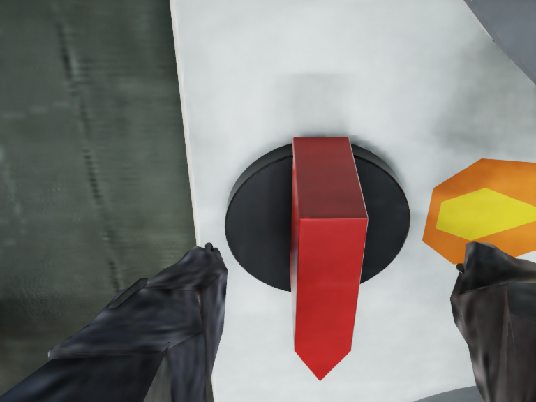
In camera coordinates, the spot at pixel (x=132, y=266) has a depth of 13.9 cm.
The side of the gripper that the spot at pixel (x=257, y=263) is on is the left.
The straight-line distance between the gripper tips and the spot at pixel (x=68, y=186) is 6.9 cm.
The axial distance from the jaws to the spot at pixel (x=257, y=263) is 1.0 cm.
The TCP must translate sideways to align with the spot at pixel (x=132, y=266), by 4.4 cm left.
